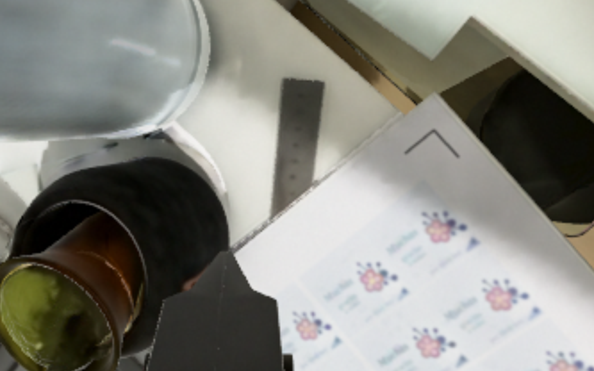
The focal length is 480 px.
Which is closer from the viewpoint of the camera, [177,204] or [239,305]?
[239,305]

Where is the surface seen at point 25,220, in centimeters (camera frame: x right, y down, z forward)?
(-13.8, 1.8, 23.3)

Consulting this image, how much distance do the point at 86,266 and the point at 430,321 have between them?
0.635 feet

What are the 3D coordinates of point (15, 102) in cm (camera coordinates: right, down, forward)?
(-9.7, -2.8, 15.4)

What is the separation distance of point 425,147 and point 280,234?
0.099 m

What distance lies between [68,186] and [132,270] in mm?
53

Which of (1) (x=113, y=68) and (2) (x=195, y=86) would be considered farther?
(2) (x=195, y=86)

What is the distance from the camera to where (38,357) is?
22.9 cm

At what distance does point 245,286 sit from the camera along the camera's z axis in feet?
0.371

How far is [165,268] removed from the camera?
22.8 cm

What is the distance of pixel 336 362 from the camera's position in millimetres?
305

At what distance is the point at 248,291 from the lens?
0.110 m

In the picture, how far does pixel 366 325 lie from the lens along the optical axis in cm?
29.9

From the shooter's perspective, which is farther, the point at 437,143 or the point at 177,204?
the point at 437,143

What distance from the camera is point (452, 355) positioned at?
0.294 meters

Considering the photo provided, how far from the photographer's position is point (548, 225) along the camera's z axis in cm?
27.5

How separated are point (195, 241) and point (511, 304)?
177mm
